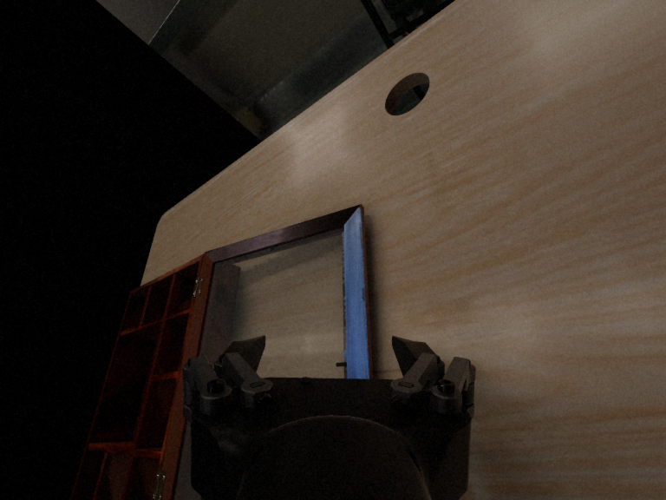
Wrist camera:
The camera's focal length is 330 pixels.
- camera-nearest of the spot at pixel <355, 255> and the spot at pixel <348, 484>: The spot at pixel <348, 484>
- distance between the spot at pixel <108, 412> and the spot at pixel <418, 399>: 46 centimeters
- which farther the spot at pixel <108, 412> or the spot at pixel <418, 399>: The spot at pixel <108, 412>
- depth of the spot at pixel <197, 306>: 34 centimeters
